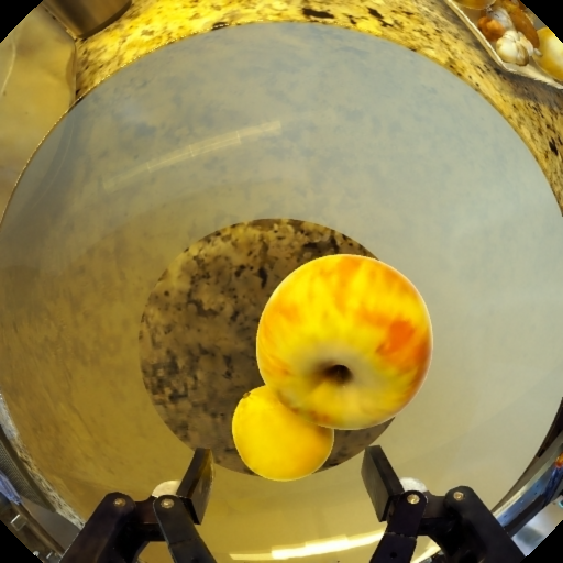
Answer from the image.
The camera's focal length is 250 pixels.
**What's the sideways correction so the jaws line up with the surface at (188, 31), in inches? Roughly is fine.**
4 to the left

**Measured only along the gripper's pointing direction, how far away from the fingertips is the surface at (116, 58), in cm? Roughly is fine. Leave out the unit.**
4

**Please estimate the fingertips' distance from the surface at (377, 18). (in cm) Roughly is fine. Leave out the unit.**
37

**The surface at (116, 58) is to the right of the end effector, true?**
No.

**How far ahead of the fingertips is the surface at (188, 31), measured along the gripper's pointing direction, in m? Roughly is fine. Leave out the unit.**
0.04

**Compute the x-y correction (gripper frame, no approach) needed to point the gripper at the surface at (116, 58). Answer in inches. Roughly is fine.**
7 to the left and 13 up

